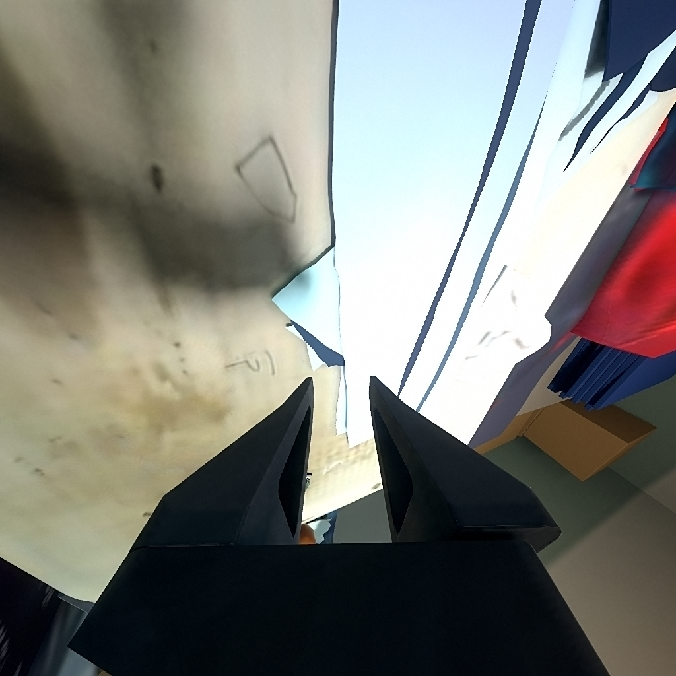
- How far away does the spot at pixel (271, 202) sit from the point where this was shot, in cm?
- About 14.6cm.
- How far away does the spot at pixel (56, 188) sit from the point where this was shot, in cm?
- About 11.1cm.
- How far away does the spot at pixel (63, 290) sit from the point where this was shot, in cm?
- About 13.1cm.
